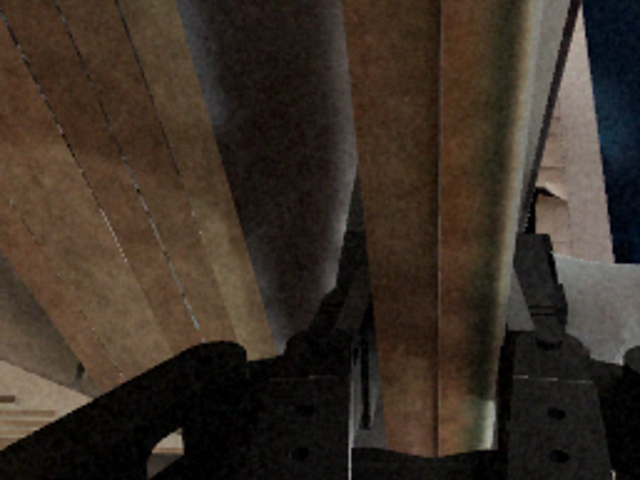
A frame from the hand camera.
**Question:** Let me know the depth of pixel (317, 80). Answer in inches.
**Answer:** I'd say 10.9 inches.

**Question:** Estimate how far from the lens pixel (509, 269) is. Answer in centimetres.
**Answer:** Approximately 10.5 centimetres.

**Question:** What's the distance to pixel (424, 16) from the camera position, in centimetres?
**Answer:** Pixel (424, 16) sits about 7.7 centimetres away.

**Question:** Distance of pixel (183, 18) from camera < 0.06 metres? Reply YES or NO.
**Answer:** NO

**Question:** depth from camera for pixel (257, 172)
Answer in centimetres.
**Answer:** That's 19.7 centimetres.

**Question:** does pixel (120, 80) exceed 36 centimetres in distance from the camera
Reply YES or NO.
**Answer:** NO

